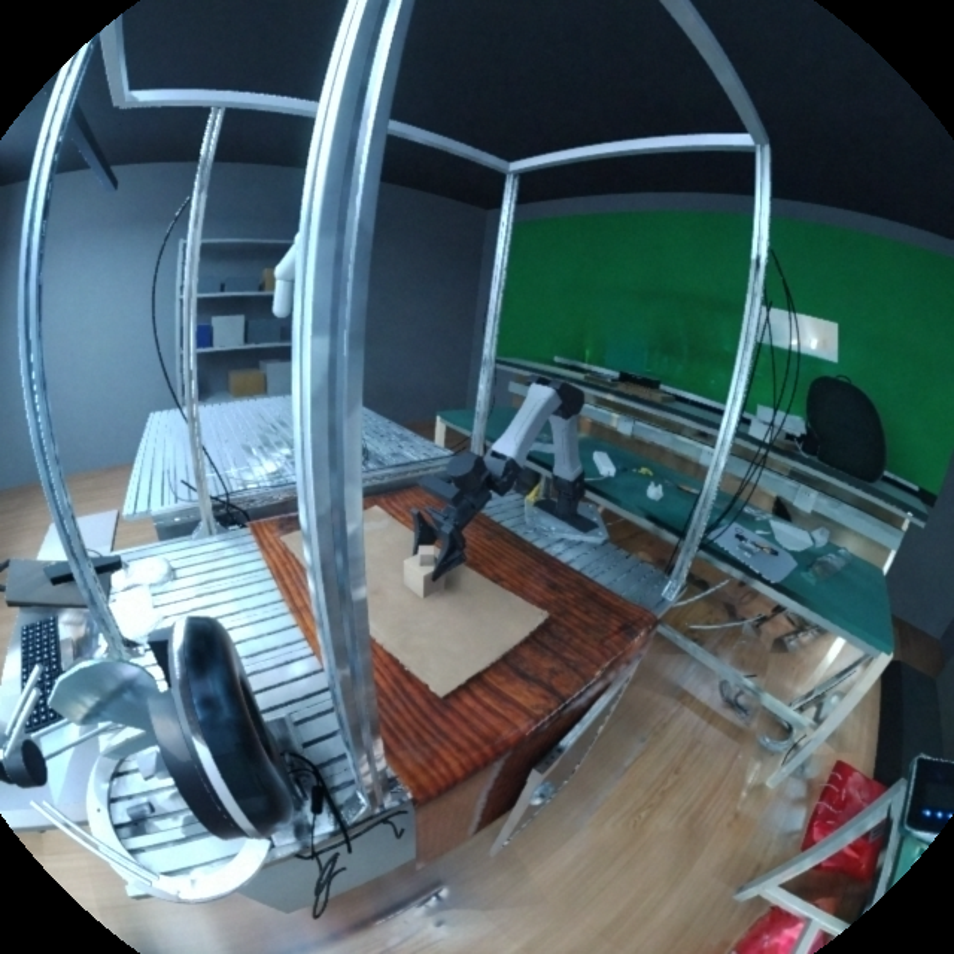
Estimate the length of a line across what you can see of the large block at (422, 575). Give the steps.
Real span ≈ 8.4 cm
Endpoints: (413, 556), (432, 593)
Span in pixels = √((432 − 413)² + (593 − 556)²) = 42 px
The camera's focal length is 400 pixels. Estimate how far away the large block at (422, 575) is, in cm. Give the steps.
Distance from the camera = focal length × real span / span in pixels = 400 × 8.4 / 42 = 80.0 cm
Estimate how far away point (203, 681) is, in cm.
24.2
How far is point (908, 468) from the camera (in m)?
0.88
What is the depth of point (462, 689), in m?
0.57
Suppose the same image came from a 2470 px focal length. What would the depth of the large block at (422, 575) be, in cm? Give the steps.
Distance from the camera = focal length × real span / span in pixels = 2470 × 8.4 / 42 = 494.0 cm
